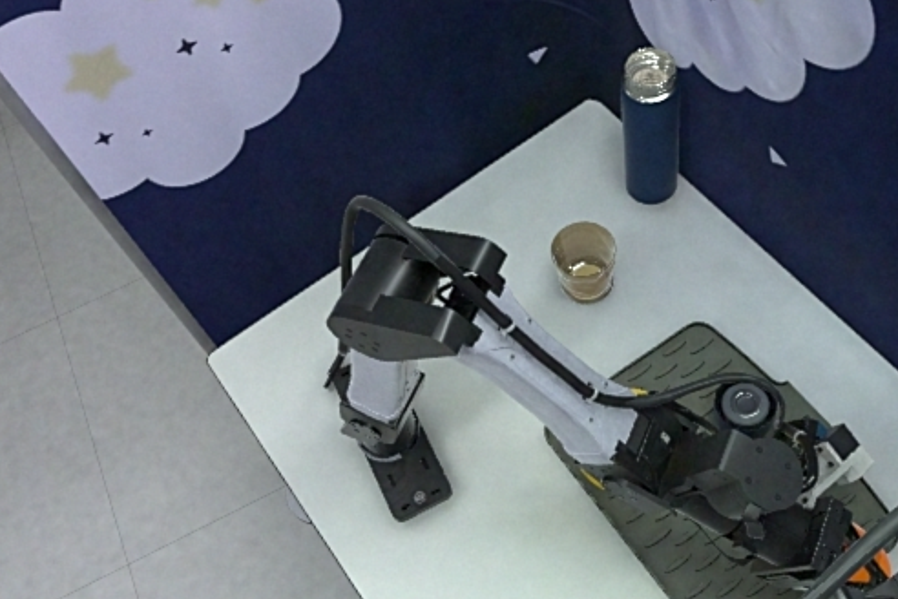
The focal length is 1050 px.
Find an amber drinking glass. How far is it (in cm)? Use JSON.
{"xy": [590, 278], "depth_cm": 116.4}
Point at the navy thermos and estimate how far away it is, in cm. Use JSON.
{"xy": [641, 119], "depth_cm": 114.8}
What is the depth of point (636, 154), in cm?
120.7
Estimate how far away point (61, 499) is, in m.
2.01
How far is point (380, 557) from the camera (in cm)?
110.6
